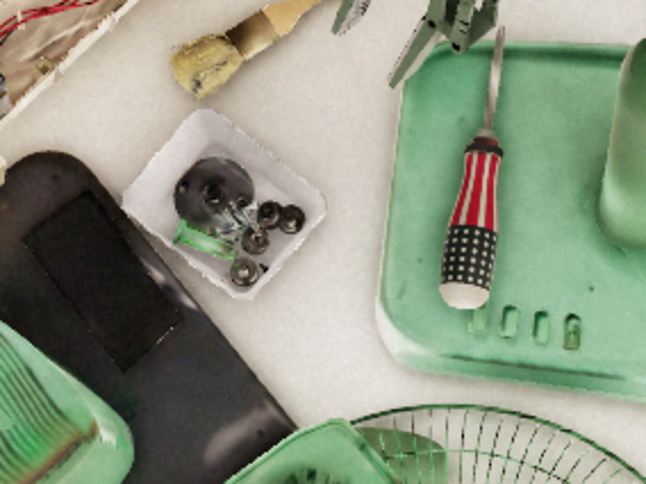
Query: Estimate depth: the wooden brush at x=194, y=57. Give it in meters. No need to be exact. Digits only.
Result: 2.0
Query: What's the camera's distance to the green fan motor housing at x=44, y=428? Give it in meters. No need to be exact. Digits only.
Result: 1.8
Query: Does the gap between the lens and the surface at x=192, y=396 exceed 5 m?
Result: No.
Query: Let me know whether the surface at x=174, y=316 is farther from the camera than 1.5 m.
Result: Yes.
